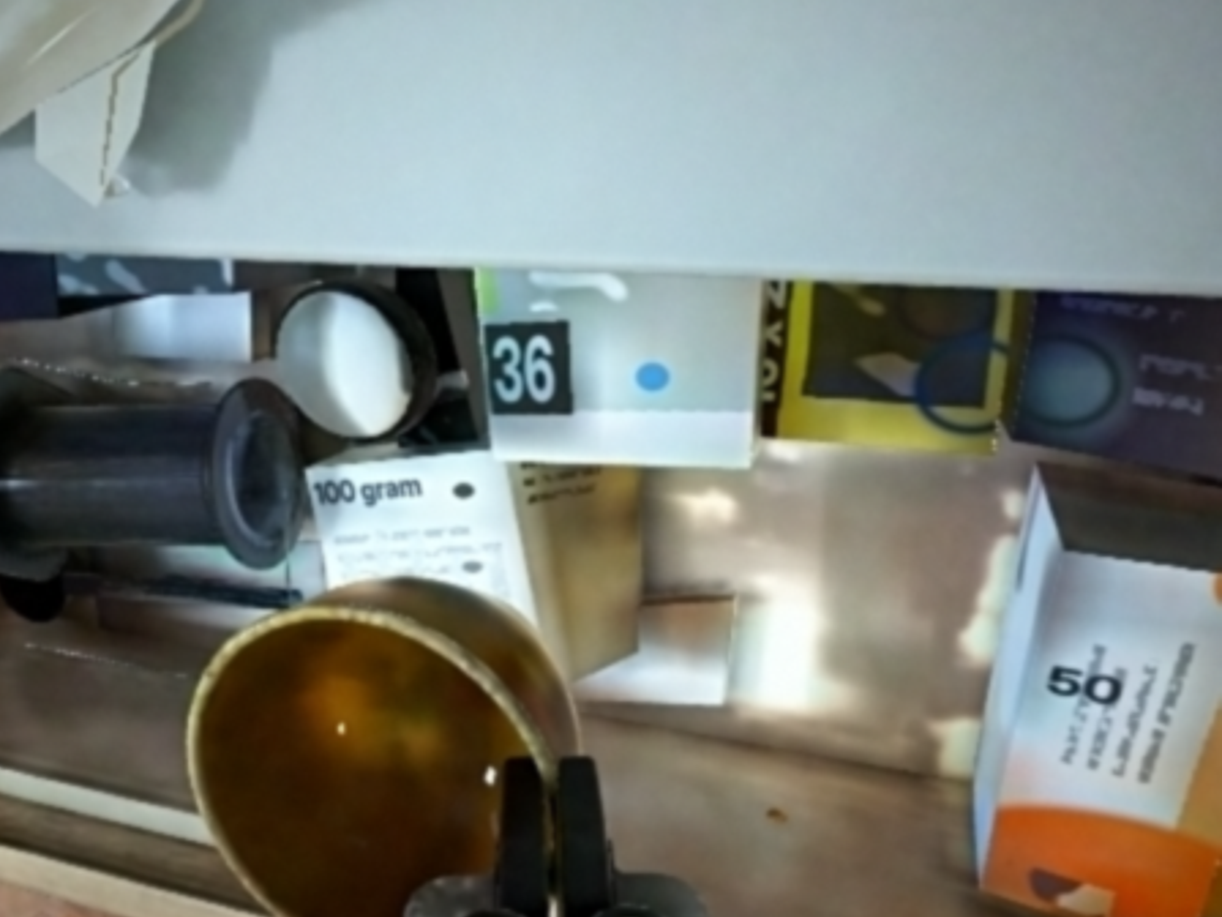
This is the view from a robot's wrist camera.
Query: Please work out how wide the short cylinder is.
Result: 61 millimetres
